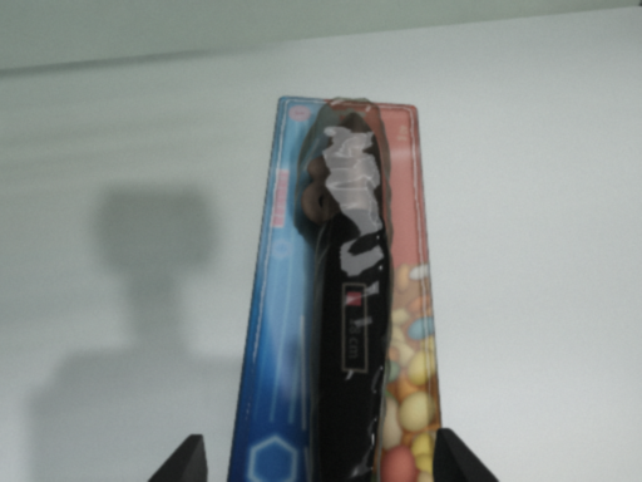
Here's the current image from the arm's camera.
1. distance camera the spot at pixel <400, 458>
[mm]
The depth is 181 millimeters.
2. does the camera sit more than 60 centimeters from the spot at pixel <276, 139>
no
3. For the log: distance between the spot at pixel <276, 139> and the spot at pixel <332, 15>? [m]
Around 0.095 meters.
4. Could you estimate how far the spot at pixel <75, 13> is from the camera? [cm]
26.6 centimeters from the camera.
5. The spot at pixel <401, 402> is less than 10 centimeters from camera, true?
no
